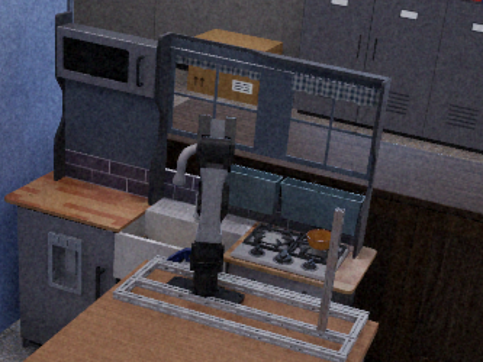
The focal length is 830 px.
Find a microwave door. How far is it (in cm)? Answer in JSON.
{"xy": [116, 73], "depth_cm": 243.5}
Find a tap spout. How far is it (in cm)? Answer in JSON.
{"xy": [182, 161], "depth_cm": 235.5}
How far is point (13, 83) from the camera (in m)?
2.454
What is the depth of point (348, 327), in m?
2.071
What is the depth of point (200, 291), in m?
2.076
